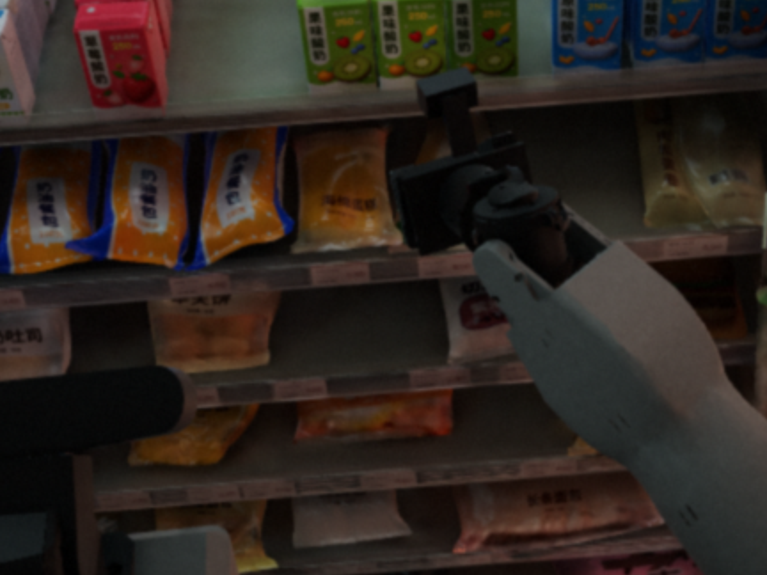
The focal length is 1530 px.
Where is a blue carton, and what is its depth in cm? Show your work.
Position in the image: (679, 4)
Opposite edges: (630, 10), (704, 13)
Size in the image = sqrt((704 - 630)^2 + (13 - 10)^2) = 74 px
Physical size ≈ 6.7 cm
Distance from the camera = focal length * physical size / size in the image = 1530 * 6.7 / 74 = 138.5 cm
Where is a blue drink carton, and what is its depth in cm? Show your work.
Position in the image: (585, 29)
Opposite edges: (552, 18), (622, 17)
Size in the image = sqrt((622 - 552)^2 + (18 - 17)^2) = 70 px
Physical size ≈ 6.3 cm
Distance from the camera = focal length * physical size / size in the image = 1530 * 6.3 / 70 = 137.7 cm
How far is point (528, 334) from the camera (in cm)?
106.3
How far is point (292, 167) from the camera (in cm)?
160.2
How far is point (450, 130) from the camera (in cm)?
117.9
